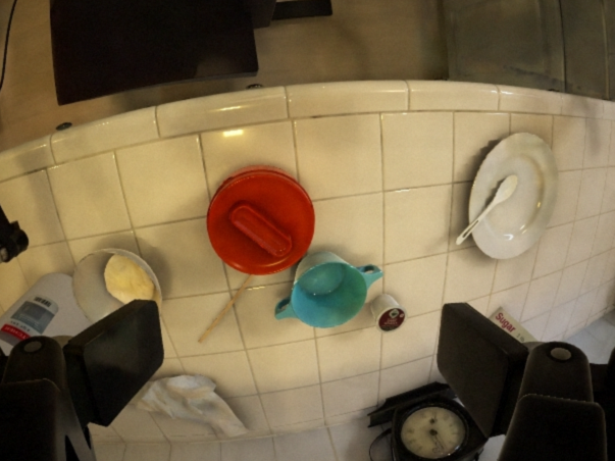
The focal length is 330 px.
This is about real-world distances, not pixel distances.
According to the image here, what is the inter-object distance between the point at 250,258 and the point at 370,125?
0.718 feet

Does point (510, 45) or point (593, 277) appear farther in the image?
point (510, 45)

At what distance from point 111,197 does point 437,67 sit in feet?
4.574

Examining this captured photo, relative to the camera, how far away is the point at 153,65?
0.800 metres

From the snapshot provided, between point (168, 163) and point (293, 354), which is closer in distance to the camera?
point (168, 163)

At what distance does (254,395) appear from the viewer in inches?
20.89

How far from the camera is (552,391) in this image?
1.37 inches

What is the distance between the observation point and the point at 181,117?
350 mm

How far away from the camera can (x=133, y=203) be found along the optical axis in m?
0.378

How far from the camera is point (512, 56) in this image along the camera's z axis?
809 millimetres

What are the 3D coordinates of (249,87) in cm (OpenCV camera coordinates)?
(-8.9, -21.7, 46.2)

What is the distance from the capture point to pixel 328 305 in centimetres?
44.7

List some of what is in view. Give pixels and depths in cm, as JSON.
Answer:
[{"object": "white spoon", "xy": [510, 186], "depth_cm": 45.0}, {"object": "white napkin", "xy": [217, 413], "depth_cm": 50.7}, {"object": "coffee pod", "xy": [380, 308], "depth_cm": 45.8}, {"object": "red lidded container", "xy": [274, 218], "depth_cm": 35.9}, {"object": "white plate", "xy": [527, 199], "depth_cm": 47.0}]

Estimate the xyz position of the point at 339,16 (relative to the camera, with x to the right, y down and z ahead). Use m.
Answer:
(0.124, -0.858, 1.129)

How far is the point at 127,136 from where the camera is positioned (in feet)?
1.135

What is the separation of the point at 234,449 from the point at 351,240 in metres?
0.487

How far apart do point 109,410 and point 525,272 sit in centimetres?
67.6

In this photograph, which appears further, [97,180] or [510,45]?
[510,45]
